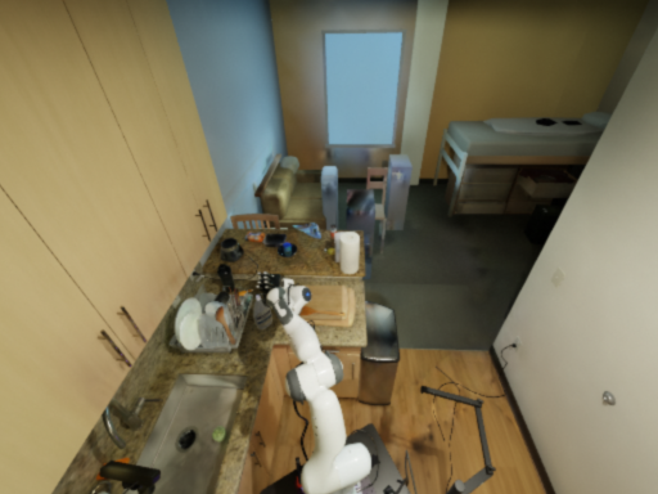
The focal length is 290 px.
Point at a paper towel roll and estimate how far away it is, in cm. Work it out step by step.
Position in the image: (350, 251)
Opposite edges: (346, 231), (346, 274)
Size in the image = 274 − 231 = 43 px
Actual size ≈ 30.7 cm
Depth = focal length × actual size ÷ size in the image = 290 × 30.7 ÷ 43 = 207.0 cm
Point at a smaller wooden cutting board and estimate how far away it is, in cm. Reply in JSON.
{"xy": [330, 293], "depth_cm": 201.2}
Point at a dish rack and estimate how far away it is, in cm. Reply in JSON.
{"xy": [228, 349], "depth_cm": 166.3}
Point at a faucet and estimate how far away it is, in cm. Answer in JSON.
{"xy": [134, 420], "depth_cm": 135.7}
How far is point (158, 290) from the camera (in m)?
1.180
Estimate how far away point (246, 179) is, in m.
3.015
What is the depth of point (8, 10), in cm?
65.3
